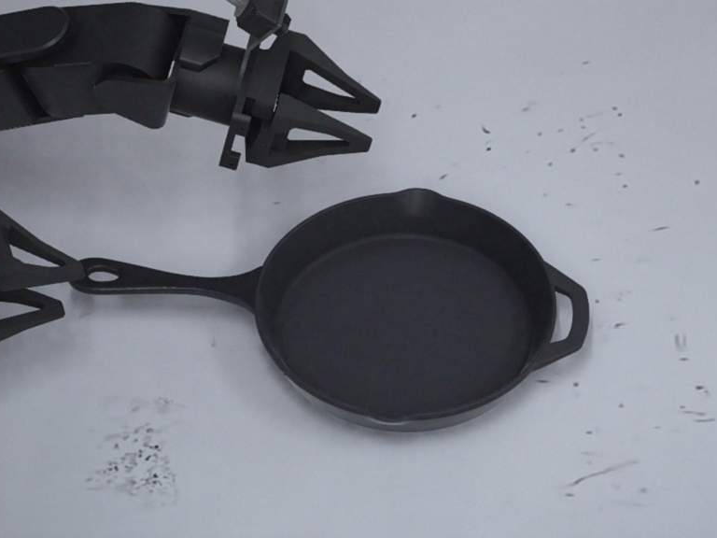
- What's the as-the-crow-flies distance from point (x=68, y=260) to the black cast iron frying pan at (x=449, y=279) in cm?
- 31 centimeters
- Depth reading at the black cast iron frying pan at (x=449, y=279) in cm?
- 230 centimeters
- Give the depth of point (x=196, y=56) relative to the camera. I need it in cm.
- 217 centimeters
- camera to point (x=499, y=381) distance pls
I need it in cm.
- 224 centimeters
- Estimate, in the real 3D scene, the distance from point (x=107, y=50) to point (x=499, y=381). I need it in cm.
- 37 centimeters
